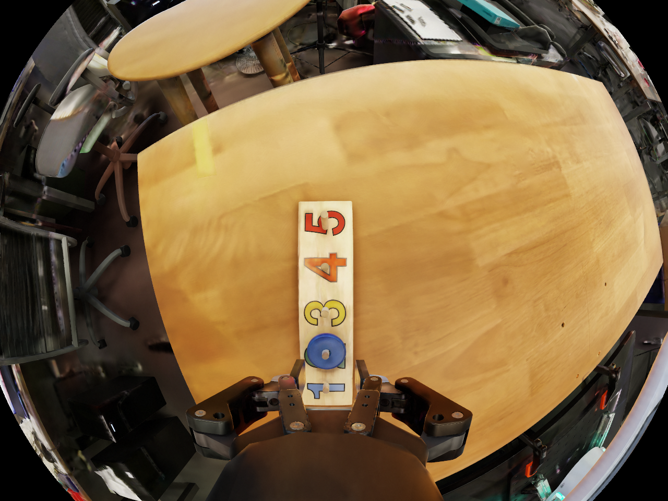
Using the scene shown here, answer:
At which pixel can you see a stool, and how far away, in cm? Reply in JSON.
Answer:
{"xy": [170, 33], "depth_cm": 25.9}

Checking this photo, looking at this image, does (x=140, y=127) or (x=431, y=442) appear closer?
(x=431, y=442)

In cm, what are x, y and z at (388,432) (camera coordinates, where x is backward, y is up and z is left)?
(-8.6, -7.9, -2.4)

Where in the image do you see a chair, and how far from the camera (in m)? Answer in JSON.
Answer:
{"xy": [99, 107], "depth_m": 0.510}

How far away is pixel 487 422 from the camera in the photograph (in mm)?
237

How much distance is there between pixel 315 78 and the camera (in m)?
0.274

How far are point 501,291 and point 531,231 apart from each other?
9.5 centimetres

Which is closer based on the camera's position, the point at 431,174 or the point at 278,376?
the point at 278,376

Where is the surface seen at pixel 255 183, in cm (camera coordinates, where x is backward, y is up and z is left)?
(-26.1, 7.4, 8.7)

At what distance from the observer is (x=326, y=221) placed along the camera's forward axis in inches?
8.17

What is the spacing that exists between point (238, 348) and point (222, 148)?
23.5 centimetres

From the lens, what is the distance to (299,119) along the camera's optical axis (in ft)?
0.880

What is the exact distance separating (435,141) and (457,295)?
0.609 ft

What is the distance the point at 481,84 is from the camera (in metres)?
0.278

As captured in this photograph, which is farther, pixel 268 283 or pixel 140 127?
pixel 140 127

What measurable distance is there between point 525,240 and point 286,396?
0.324 m

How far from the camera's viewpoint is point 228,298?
0.251 m

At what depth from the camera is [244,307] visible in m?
0.250

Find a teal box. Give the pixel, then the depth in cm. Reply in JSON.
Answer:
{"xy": [475, 7], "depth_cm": 47.7}

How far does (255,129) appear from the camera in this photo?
0.877 feet
